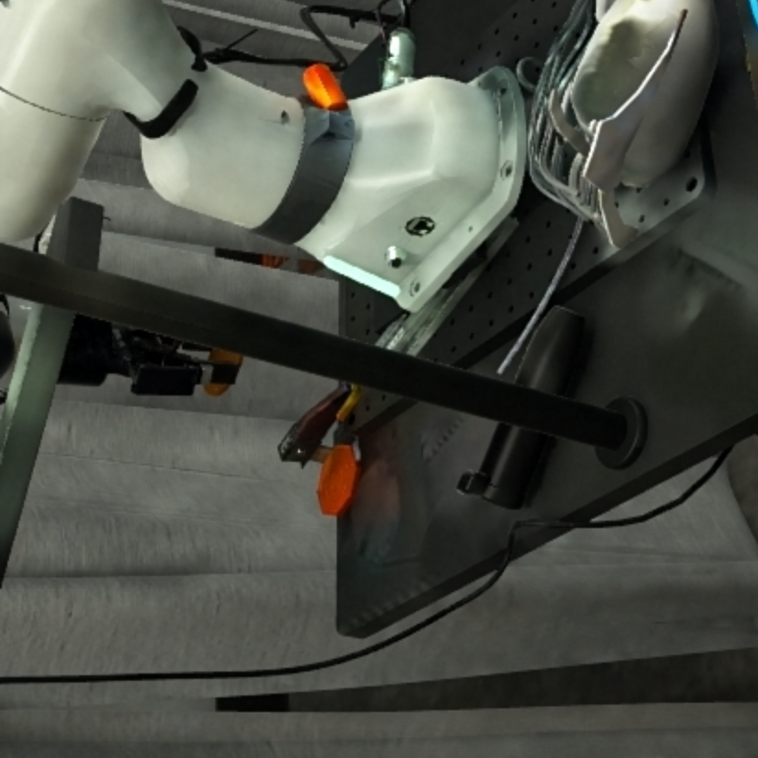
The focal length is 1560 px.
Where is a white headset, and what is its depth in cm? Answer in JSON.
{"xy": [652, 6], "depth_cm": 103.0}
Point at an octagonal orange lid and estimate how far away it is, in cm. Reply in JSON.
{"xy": [330, 499], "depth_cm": 138.6}
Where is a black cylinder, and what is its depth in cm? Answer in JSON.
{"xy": [508, 492], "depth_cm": 112.4}
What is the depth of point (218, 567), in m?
1.60
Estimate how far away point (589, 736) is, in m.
1.78
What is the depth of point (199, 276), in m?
1.82
